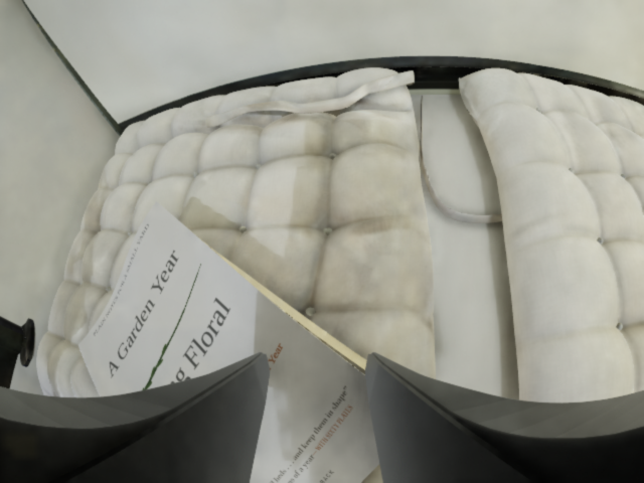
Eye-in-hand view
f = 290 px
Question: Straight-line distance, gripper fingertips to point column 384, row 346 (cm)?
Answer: 5.6

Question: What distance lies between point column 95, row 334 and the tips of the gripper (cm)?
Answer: 19.2

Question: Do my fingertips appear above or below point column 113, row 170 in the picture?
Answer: below

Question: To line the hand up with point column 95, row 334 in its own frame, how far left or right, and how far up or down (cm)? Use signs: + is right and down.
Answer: -17.5, 6.2

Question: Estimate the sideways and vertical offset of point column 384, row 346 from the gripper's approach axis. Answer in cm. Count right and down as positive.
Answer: 3.4, 3.1

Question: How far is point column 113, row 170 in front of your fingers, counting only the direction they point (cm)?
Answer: 24.6

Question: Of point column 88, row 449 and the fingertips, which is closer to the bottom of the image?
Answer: point column 88, row 449

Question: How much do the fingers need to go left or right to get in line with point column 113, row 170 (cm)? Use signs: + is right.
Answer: -27.1

